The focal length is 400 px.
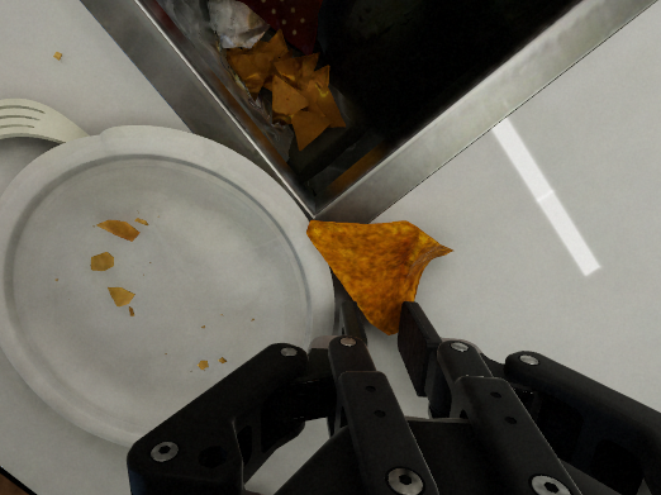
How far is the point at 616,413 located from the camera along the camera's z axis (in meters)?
0.101

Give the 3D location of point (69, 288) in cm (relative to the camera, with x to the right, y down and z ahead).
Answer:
(-11.9, 1.8, 17.1)

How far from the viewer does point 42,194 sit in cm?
15.0

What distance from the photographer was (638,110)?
168 mm

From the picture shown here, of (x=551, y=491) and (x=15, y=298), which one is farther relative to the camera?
(x=15, y=298)

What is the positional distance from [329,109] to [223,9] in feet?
0.469

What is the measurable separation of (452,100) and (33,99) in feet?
0.535

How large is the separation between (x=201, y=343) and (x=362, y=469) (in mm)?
127

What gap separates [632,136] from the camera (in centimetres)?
17.1

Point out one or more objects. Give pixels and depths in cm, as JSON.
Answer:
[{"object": "crumpled napkin", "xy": [239, 28], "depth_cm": 41.4}, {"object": "orange corn chip", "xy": [353, 257], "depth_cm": 15.9}]

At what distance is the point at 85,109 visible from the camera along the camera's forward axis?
155 mm

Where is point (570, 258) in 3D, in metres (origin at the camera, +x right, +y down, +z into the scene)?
(0.100, 0.006, 0.182)

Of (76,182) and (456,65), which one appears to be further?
(456,65)

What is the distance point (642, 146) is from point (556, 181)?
1.28 inches

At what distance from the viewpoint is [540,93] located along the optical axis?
6.47 inches

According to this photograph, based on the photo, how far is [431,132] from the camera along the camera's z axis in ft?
0.539

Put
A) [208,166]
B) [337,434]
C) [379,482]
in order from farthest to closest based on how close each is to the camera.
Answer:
1. [208,166]
2. [337,434]
3. [379,482]

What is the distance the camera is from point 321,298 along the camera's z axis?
165mm
